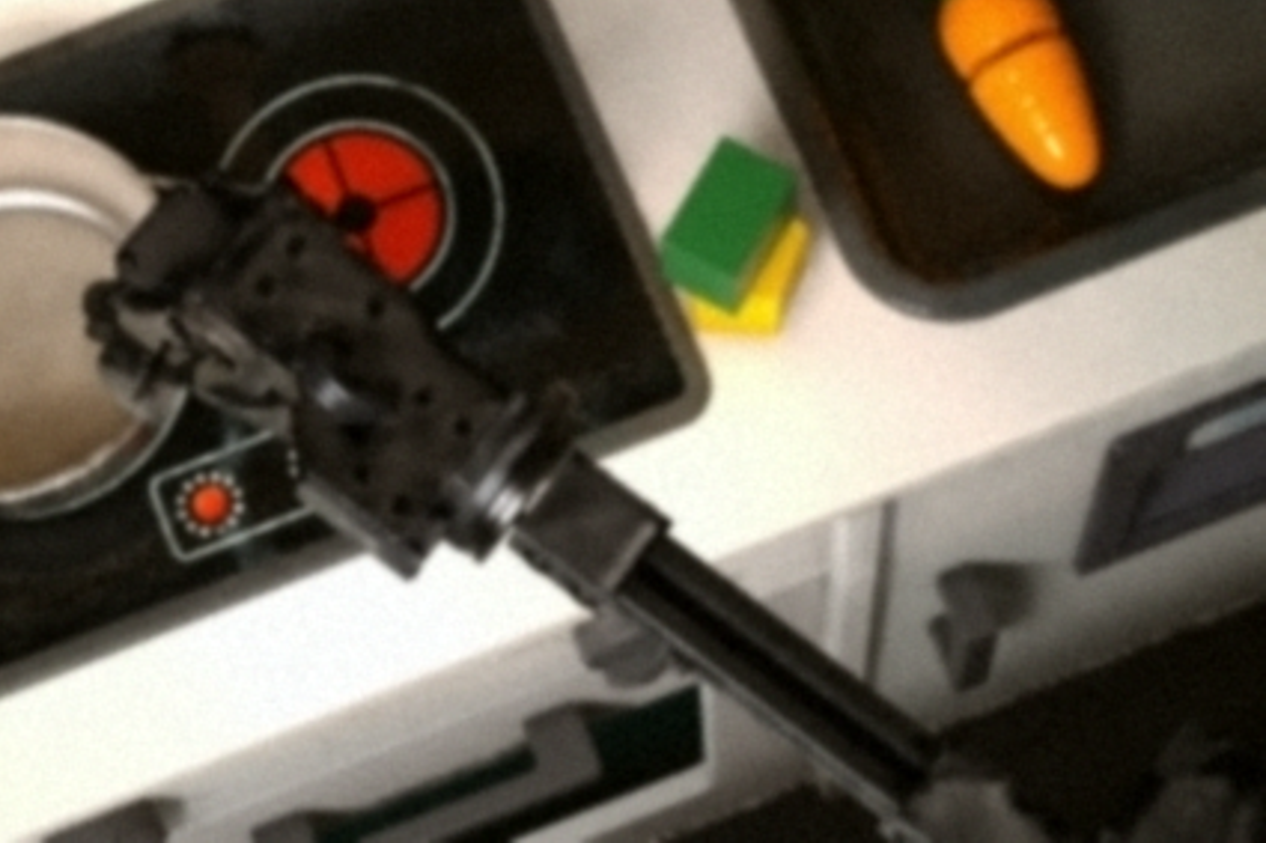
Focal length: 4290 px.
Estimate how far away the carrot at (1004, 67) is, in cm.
137.3
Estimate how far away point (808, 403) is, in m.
1.324
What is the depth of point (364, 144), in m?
1.357
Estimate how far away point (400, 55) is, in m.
1.366
